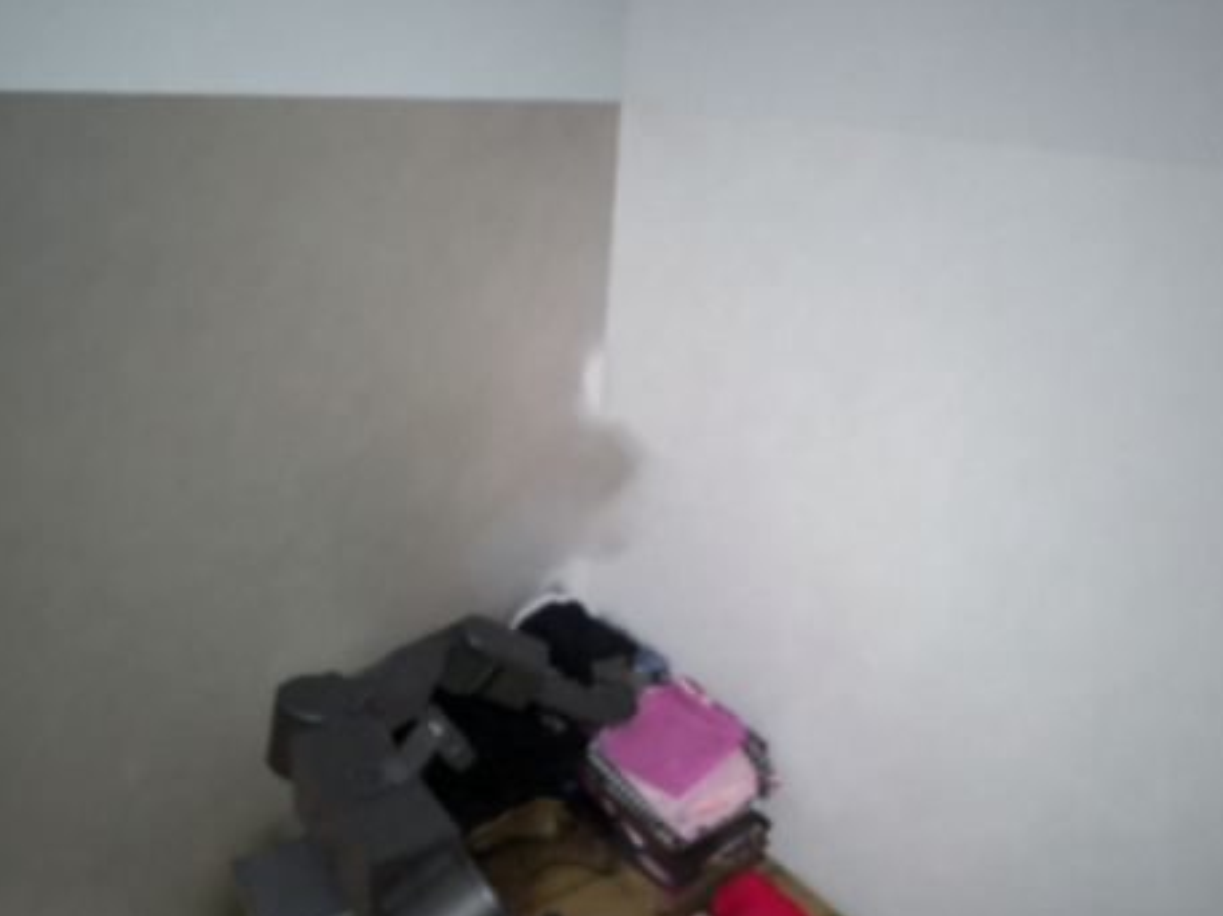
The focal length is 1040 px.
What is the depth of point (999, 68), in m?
1.352
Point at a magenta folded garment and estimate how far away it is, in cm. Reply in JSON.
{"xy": [686, 729], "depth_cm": 192.7}
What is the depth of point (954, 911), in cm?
164.5
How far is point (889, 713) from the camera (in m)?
1.686
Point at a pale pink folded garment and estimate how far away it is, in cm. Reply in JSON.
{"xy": [707, 802], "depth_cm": 179.2}
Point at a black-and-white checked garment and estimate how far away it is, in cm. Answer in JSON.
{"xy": [753, 743], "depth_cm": 193.4}
